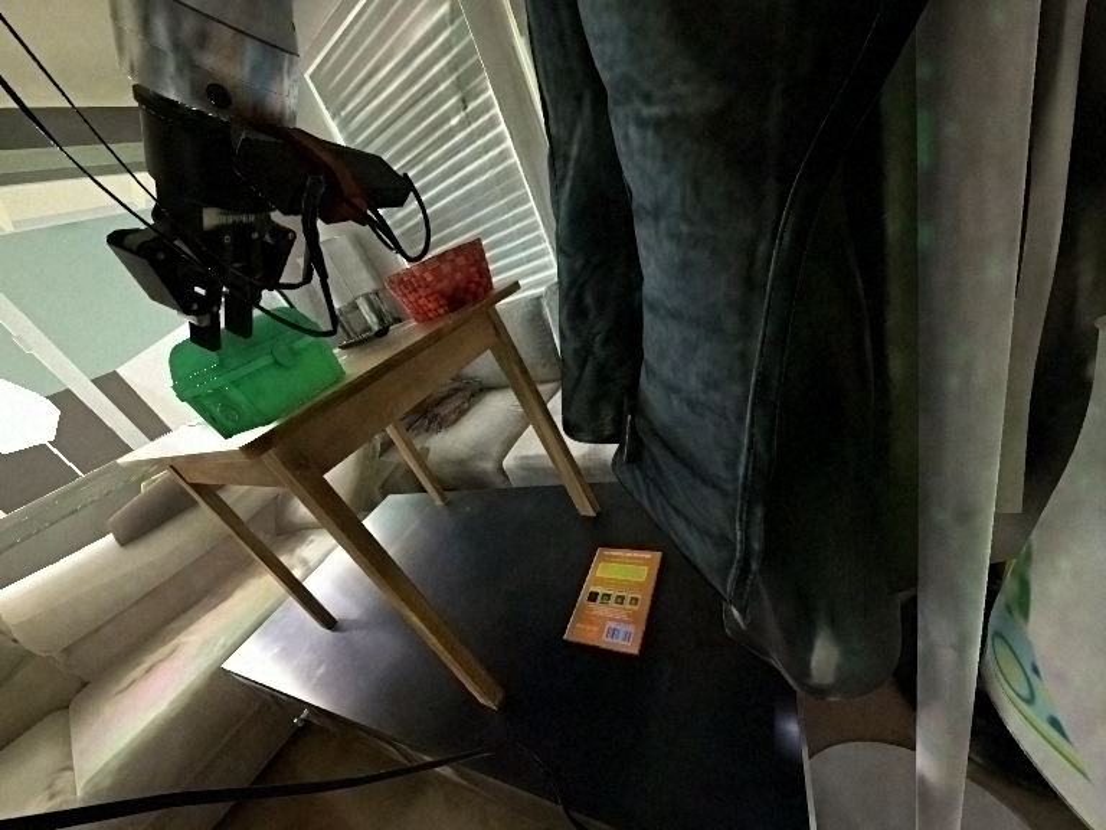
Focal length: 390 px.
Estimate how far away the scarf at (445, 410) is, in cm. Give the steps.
Actual span ≈ 37.0 cm
Edges: (424, 430), (479, 380)
Span in pixels = √((479 − 424)² + (430 − 380)²) = 74 px
Depth = focal length × actual span ÷ span in pixels = 390 × 37.0 ÷ 74 = 195.0 cm
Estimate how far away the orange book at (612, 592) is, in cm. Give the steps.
Actual span ≈ 19.1 cm
Edges: (600, 648), (623, 549)
Span in pixels = √((623 − 600)² + (648 − 549)²) = 102 px
Depth = focal length × actual span ÷ span in pixels = 390 × 19.1 ÷ 102 = 73.0 cm
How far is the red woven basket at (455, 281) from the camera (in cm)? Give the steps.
Actual span ≈ 16.5 cm
Edges: (401, 302), (487, 264)
Span in pixels = √((487 − 401)² + (302 − 264)²) = 94 px
Depth = focal length × actual span ÷ span in pixels = 390 × 16.5 ÷ 94 = 68.5 cm
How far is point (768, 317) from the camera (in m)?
0.194
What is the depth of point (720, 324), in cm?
21.9
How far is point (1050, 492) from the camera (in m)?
0.341
